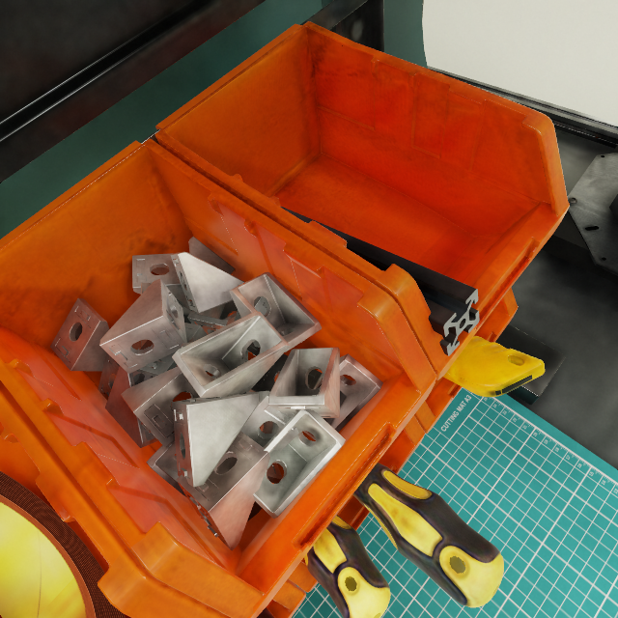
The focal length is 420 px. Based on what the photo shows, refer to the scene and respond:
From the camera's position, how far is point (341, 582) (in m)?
0.184

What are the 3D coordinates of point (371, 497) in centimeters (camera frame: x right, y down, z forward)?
(3.1, 9.3, 20.8)

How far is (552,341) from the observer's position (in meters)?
0.425

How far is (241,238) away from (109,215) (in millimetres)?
63

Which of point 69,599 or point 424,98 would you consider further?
point 424,98

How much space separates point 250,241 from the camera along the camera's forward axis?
177mm

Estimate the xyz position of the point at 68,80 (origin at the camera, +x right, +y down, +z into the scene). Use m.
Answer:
(-0.093, -0.088, 0.162)

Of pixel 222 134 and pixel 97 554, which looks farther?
pixel 222 134

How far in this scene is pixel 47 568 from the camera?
15.7 centimetres

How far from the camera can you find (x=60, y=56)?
0.157 m

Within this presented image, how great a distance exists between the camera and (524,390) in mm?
383

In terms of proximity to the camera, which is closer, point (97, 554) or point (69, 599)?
point (69, 599)

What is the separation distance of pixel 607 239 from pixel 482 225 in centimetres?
29.1

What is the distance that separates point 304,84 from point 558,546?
0.387 meters

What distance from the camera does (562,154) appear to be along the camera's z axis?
0.556 metres

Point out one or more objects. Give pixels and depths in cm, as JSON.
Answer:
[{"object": "silver corner bracket", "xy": [194, 424], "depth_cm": 14.6}, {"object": "silver triangular metal bracket", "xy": [232, 377], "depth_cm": 14.8}]

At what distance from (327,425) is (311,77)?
19.3cm

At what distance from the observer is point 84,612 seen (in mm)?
142
